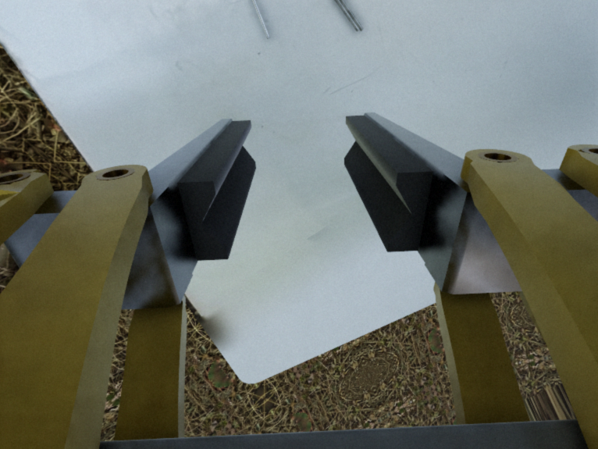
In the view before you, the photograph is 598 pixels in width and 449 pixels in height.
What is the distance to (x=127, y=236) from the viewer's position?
3.5cm

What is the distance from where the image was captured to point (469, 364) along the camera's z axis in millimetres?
48

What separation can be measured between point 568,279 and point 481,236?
32mm

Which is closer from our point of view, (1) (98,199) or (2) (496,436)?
(2) (496,436)

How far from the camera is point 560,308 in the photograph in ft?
0.074

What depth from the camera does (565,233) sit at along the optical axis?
0.030 metres

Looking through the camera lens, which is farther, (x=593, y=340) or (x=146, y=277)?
(x=146, y=277)

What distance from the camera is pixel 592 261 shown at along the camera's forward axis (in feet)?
0.085

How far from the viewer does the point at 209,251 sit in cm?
7.1

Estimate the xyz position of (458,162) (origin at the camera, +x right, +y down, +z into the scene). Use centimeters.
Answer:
(3.4, -1.3, 6.4)

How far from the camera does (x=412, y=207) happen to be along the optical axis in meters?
0.066

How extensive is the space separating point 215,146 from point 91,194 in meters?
0.047

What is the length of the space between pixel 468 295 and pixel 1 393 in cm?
6.8

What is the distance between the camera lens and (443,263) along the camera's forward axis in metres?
0.060

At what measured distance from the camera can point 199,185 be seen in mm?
63

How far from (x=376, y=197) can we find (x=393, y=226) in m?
0.017

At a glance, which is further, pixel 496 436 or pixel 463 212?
pixel 463 212

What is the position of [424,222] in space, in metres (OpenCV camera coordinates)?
(0.028, 0.000, 0.068)

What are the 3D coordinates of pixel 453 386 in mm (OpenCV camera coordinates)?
(25, 26, 48)
